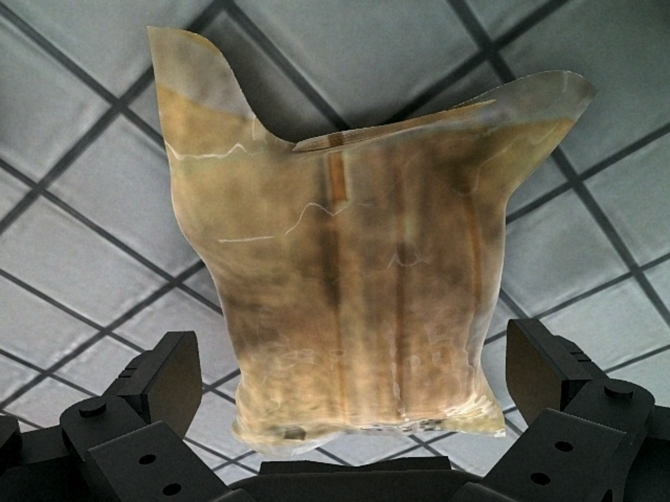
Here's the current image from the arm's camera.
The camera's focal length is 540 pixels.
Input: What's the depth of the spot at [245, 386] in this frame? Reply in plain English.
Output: Along the camera's viewing axis, the spot at [245, 386] is 16.7cm out.
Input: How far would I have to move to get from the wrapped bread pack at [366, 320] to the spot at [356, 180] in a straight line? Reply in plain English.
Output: The estimated distance from the spot at [356, 180] to the wrapped bread pack at [366, 320] is 3.8cm.
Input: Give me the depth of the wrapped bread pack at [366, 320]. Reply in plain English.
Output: The estimated depth of the wrapped bread pack at [366, 320] from the camera is 13.4cm.
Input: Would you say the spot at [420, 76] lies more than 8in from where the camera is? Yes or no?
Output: no
